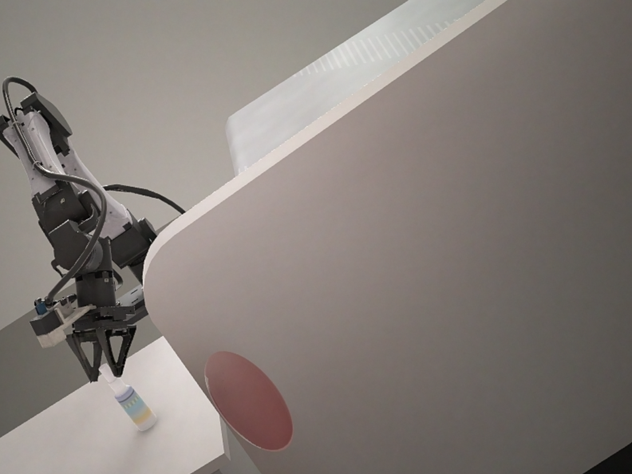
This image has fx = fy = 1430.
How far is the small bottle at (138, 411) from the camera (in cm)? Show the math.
Actual size ≈ 7.8 cm
Opposite edges: (119, 387), (150, 426)
Size in the image = √((150 - 119)² + (426 - 387)²) = 50 px
Depth = focal length × actual size / size in the image = 1430 × 7.8 / 50 = 223.1 cm
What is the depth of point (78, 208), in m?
2.108
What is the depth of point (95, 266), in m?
2.069
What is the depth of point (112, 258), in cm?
246.5
